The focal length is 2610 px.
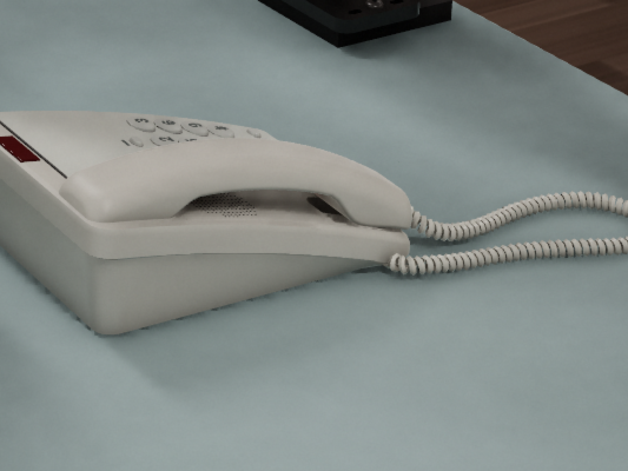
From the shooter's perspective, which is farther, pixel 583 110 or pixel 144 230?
pixel 583 110

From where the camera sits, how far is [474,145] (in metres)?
1.625

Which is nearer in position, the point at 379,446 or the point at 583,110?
the point at 379,446

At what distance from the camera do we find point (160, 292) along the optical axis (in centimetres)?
139.4

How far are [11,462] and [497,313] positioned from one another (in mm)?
301

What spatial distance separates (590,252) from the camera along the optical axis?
150.2cm

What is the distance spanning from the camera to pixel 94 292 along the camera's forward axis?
1.377 m

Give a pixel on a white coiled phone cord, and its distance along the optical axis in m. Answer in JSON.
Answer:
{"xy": [436, 265], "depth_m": 1.464}

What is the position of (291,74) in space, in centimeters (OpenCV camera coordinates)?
(-1.5, -10.5, 170.9)

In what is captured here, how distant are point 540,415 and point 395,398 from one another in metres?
0.075

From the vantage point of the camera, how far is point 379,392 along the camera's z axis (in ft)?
4.444

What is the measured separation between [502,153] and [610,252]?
5.64 inches

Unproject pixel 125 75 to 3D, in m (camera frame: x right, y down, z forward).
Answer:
(-0.123, -0.104, 1.696)

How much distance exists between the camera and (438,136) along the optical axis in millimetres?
1635

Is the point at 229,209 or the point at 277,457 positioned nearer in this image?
the point at 277,457

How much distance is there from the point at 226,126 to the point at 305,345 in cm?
21.3

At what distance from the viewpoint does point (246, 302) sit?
1435 mm

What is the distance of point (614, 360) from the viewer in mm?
1394

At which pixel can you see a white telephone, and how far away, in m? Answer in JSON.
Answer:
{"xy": [145, 172], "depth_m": 1.373}
